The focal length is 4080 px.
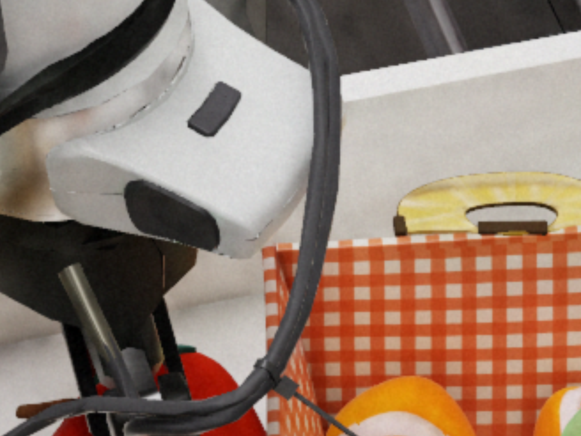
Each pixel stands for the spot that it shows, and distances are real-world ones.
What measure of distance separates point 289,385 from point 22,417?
251 millimetres

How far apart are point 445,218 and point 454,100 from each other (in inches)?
3.18

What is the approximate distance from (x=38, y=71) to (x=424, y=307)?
0.825 feet

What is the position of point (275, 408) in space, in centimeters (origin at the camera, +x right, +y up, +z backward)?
(-0.5, -6.3, -136.2)

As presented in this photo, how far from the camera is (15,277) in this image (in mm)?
1310

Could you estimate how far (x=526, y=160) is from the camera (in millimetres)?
1522

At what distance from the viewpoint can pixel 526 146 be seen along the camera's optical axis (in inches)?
59.71

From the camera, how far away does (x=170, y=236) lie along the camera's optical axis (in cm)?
125.0

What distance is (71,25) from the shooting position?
1210 mm

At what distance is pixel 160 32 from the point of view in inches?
48.71

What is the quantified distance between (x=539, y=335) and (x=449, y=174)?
4.10 inches

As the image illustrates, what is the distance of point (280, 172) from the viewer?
1.242 metres

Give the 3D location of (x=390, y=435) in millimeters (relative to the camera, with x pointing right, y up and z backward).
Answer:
(35, -75, -1410)

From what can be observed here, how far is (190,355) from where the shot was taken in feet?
4.659

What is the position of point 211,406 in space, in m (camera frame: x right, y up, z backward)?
(-0.023, -0.055, -1.187)

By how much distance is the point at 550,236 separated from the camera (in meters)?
1.415
